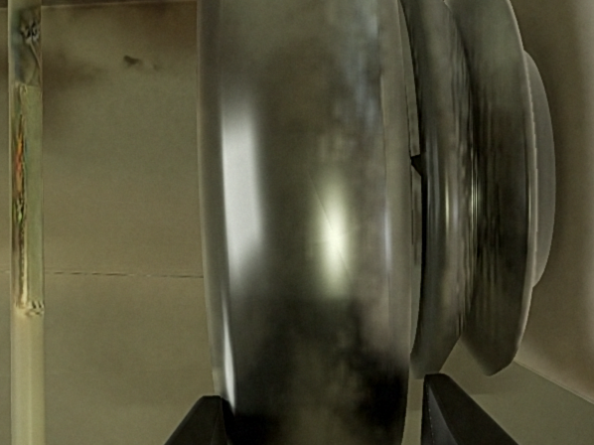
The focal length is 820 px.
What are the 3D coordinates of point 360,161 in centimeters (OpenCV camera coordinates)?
(0.7, -0.7, 9.4)

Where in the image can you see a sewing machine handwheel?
(413, 213)

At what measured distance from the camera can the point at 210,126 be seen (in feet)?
0.322

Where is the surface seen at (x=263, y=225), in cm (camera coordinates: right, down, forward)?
(-0.4, 0.0, 9.4)

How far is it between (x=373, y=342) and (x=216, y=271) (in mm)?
21

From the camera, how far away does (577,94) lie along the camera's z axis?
11.9 cm

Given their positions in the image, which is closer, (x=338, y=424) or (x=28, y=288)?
(x=338, y=424)

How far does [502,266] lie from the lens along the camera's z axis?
0.121 meters

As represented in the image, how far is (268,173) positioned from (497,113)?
4.2 centimetres

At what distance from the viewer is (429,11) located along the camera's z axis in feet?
0.401

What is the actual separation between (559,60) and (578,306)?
38mm

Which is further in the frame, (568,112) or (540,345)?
(540,345)

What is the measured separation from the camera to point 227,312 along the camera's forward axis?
9.9cm

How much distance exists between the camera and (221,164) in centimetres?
9.6

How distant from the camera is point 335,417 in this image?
0.338 feet

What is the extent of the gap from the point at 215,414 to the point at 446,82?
0.181 ft

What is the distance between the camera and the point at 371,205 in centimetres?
9.5

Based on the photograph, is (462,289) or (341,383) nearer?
(341,383)
